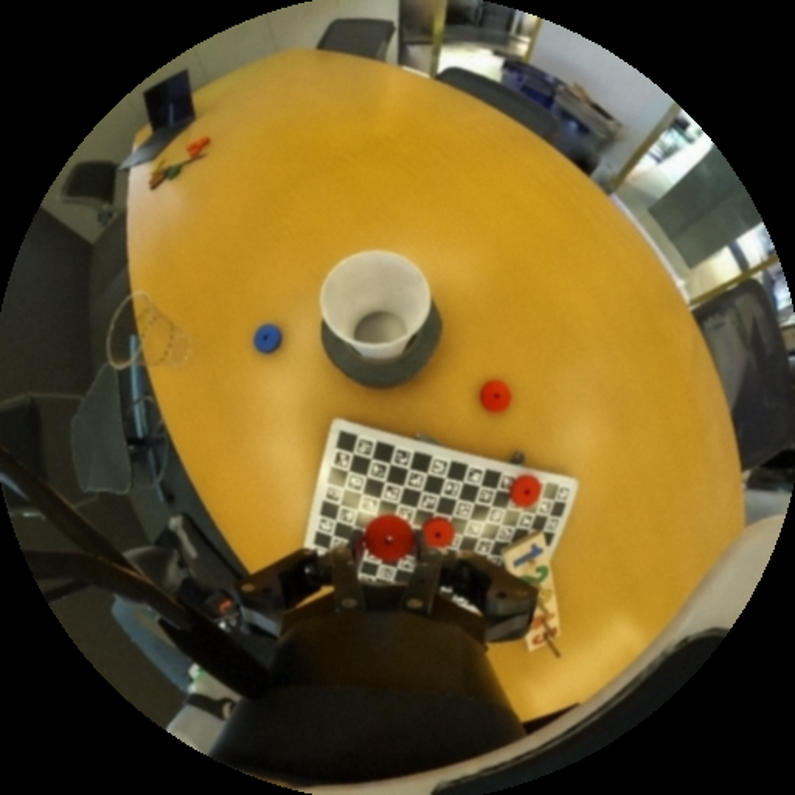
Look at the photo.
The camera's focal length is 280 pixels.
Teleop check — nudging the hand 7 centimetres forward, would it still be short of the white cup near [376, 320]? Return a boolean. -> true
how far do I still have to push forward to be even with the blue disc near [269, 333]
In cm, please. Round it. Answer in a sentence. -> Moving straight along its axis, the tool tip reaches the level of the blue disc near [269, 333] after 11 centimetres.
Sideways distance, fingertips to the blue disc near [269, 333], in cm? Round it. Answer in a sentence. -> Lining my fingers up with the blue disc near [269, 333] takes a sideways move of 15 centimetres left.
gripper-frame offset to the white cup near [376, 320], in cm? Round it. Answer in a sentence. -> Using the gripper's own axes, the move from the fingertips to the white cup near [376, 320] is 2 centimetres left, 20 centimetres up and 11 centimetres forward.
